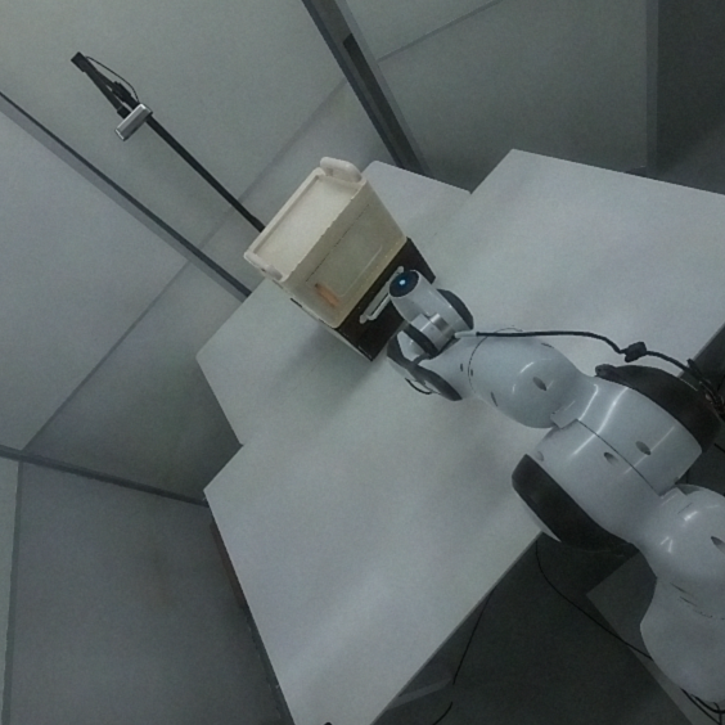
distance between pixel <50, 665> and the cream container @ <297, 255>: 132 centimetres.
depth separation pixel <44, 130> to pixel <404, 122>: 68 centimetres.
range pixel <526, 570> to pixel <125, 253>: 183 centimetres.
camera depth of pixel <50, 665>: 122 centimetres.
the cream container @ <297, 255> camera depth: 105 centimetres.
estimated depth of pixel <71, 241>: 131 centimetres.
